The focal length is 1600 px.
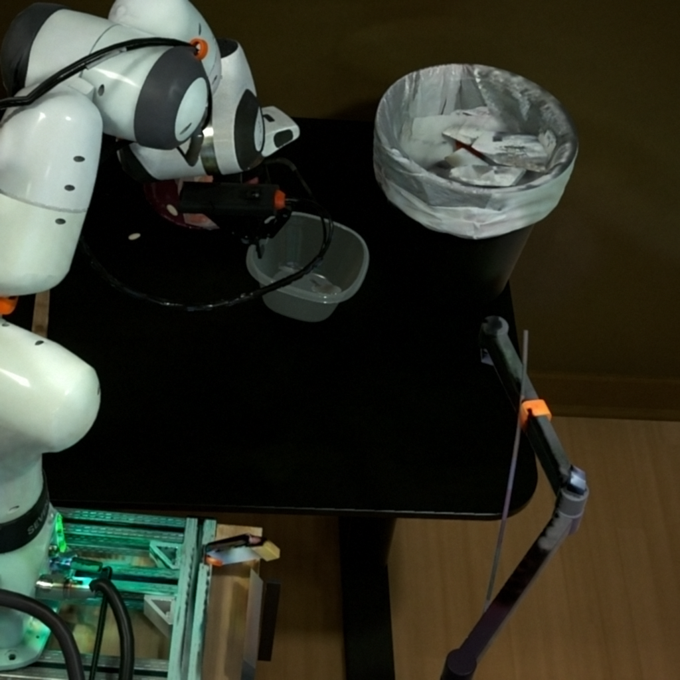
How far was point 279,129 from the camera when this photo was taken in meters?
2.140

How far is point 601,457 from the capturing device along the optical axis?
3135mm

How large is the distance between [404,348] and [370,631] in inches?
26.48

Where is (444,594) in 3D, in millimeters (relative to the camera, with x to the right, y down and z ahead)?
(188, 456, 2878)

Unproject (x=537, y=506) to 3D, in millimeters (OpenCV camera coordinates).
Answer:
(374, 315, 3036)

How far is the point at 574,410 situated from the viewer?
3.189 meters

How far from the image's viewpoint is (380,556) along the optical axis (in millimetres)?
2824

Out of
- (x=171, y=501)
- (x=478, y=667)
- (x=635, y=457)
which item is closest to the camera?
(x=171, y=501)

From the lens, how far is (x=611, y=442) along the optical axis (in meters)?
3.163

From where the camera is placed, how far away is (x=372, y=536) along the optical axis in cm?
277.4

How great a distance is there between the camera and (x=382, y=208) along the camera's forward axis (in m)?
2.516

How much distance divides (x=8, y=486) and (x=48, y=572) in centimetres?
18.2

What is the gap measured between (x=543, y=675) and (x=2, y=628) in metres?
1.274

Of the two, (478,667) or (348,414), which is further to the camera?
(478,667)

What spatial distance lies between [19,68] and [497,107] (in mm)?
915

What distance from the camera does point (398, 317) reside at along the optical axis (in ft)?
7.739

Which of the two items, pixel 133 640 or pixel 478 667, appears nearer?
pixel 133 640
